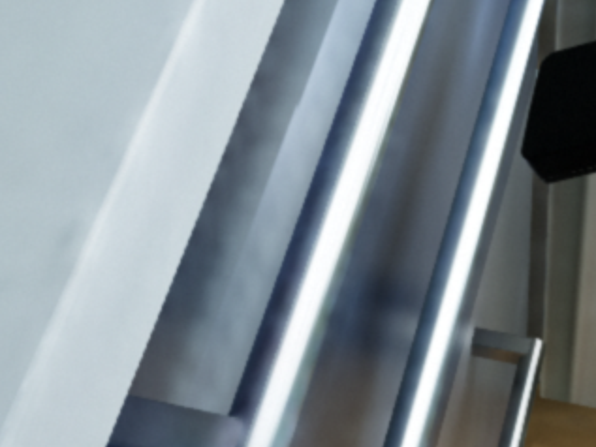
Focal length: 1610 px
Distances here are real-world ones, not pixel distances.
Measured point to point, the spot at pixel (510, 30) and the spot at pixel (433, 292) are 11.4cm apart.
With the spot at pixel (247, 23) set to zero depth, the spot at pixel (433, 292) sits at 21.8cm.
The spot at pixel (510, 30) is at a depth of 56.8cm.
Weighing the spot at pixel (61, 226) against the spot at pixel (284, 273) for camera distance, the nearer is the spot at pixel (61, 226).
